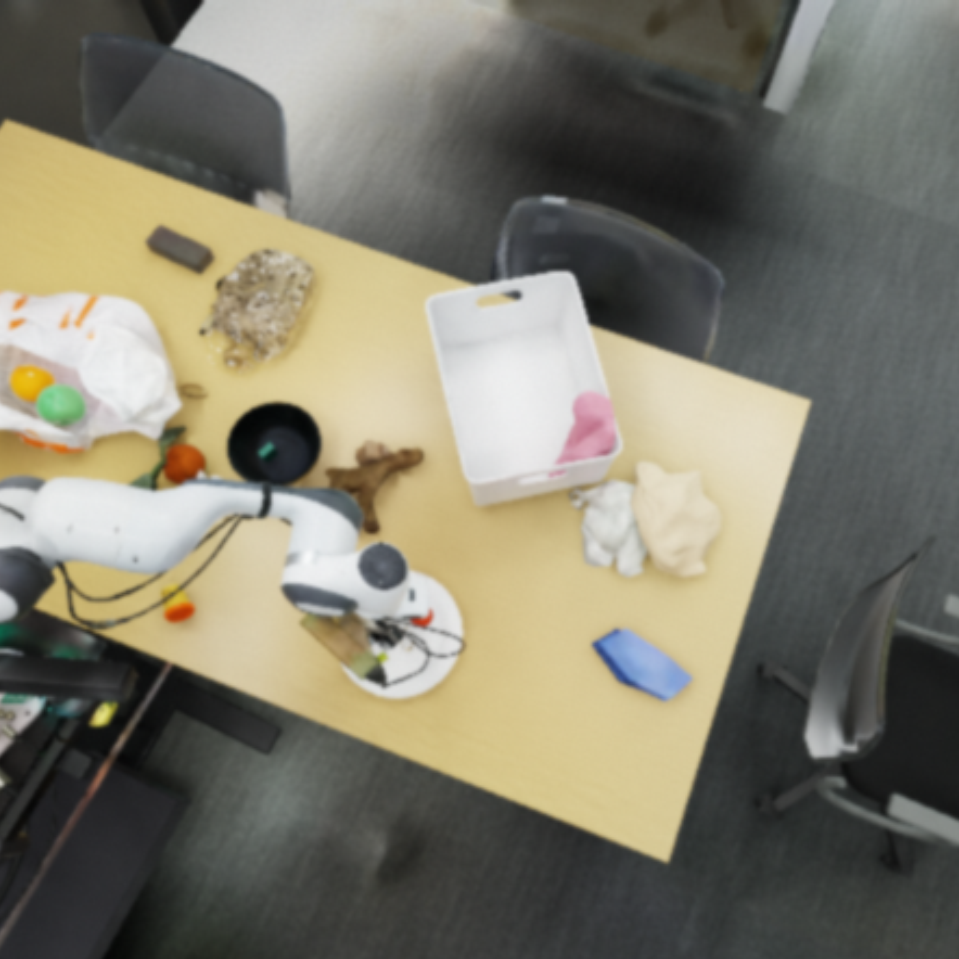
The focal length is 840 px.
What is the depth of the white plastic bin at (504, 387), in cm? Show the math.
Actual size ≈ 40.4 cm
Opposite edges: (500, 282), (551, 491)
Size in pixels = √((551 - 500)² + (491 - 282)²) = 215 px
Distance = focal length · actual size / size in pixels = 840 · 40.4 / 215 = 157.8 cm
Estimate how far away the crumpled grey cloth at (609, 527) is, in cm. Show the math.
Actual size ≈ 17.0 cm
Opposite edges: (600, 486), (621, 574)
Size in pixels = √((621 - 600)² + (574 - 486)²) = 90 px
Distance = focal length · actual size / size in pixels = 840 · 17.0 / 90 = 158.7 cm
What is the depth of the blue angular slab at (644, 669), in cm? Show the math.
Actual size ≈ 16.7 cm
Opposite edges: (599, 638), (678, 692)
Size in pixels = √((678 - 599)² + (692 - 638)²) = 96 px
Distance = focal length · actual size / size in pixels = 840 · 16.7 / 96 = 146.1 cm
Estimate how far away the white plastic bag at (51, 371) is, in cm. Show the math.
Actual size ≈ 29.3 cm
Opposite edges: (49, 451), (54, 295)
Size in pixels = √((54 - 49)² + (451 - 295)²) = 156 px
Distance = focal length · actual size / size in pixels = 840 · 29.3 / 156 = 157.8 cm
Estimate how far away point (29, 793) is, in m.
1.006
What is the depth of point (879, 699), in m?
1.282
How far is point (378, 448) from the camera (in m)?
1.560
